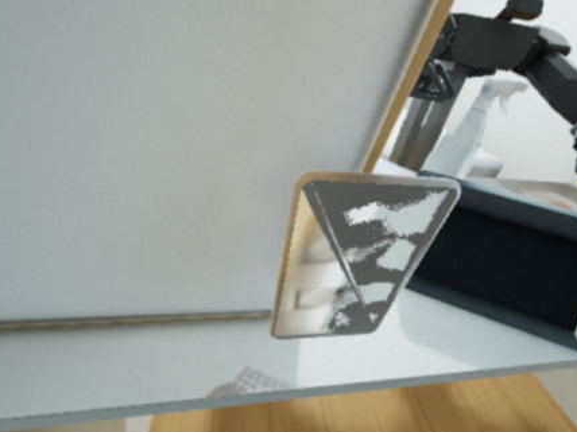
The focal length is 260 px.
The estimated depth of the rounded rectangular panel seen at (351, 257) from the camera is 15.3 centimeters.
Between the white spray bottle seen at (448, 155) and the point at (61, 4), the lens is nearest to the point at (61, 4).
Looking through the camera, the point at (467, 217) is about 37.8 centimeters away.
The distance separating the point at (61, 4) and the rounded rectangular panel seen at (351, 257) is roughly 16.4 centimeters.
In camera coordinates, the point at (556, 92) has a depth of 76.3 centimeters.
The estimated depth of the point at (468, 43) from the camera is 79.2 centimeters.
Along the optical axis, the point at (446, 403) is offset behind the point at (364, 330) by 77.1 centimeters.
From the viewpoint of this photo, the point at (299, 323) is 18.7 centimeters away.
